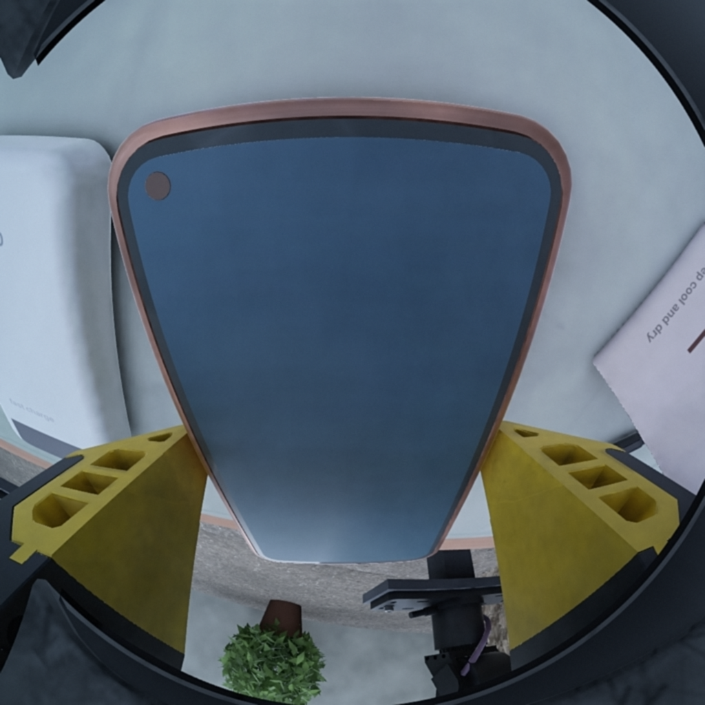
Of the two, the phone seen at <316, 237> and the point at <594, 361>, the one nearest the camera is the phone seen at <316, 237>.
Along the camera's viewing axis, the point at <658, 426> is 9 cm out.
Judging by eye, the point at <180, 451> is 8 cm from the camera.
A straight line from the point at <180, 451> to the phone seen at <316, 237> would be 6 cm long.
The point at <194, 309> is at a depth of 6 cm.
